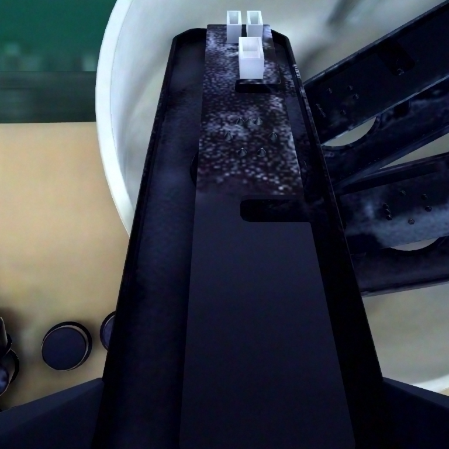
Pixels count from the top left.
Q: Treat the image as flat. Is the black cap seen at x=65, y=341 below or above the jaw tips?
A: Above
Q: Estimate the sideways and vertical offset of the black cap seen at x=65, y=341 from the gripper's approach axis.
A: Left 2.7 inches and down 1.0 inches
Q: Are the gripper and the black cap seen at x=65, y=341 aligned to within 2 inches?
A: No
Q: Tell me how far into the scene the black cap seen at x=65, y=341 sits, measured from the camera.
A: Approximately 6.4 inches
